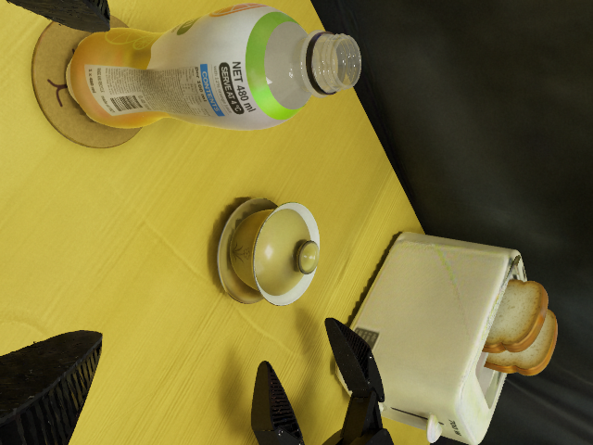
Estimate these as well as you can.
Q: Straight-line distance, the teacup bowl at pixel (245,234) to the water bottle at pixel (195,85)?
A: 8.2 inches
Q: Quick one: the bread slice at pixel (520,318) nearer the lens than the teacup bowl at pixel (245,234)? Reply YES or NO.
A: NO
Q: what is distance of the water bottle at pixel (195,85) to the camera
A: 11.8 inches
